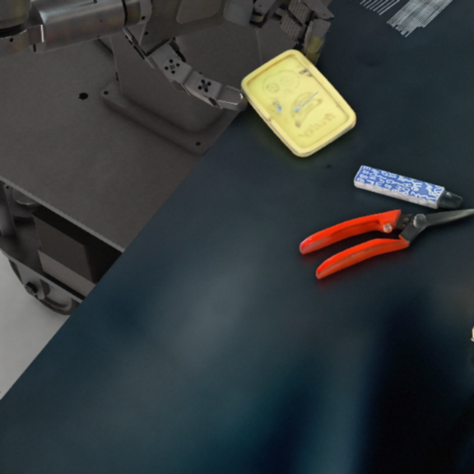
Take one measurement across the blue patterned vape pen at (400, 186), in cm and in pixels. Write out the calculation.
Actual size ≈ 10.8 cm
Edge pixels: (356, 175), (460, 203)
Apparent size = √((460 − 356)² + (203 − 175)²) = 108 px
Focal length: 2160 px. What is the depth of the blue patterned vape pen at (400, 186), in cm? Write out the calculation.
Distance from the camera = focal length × actual size ÷ apparent size = 2160 × 10.8 ÷ 108 = 216.0 cm
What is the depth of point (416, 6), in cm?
228.2
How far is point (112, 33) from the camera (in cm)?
210.4
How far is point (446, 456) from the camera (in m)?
1.902
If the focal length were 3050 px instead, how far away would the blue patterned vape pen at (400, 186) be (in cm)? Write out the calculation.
Distance from the camera = focal length × actual size ÷ apparent size = 3050 × 10.8 ÷ 108 = 305.0 cm
